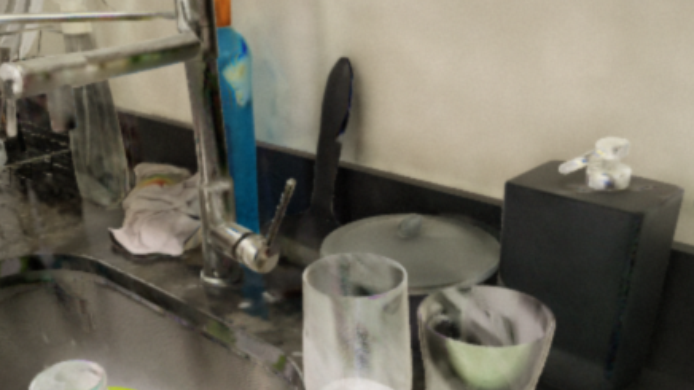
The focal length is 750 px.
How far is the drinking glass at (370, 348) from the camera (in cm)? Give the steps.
Real size ≈ 6.9 cm
Opposite edges: (304, 350), (410, 348)
Size in the image = sqrt((410 - 304)^2 + (350 - 348)^2) = 106 px
Distance = focal length * real size / size in the image = 750 * 6.9 / 106 = 48.8 cm
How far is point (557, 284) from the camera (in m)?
0.53
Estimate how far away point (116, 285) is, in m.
0.82
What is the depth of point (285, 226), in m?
0.78
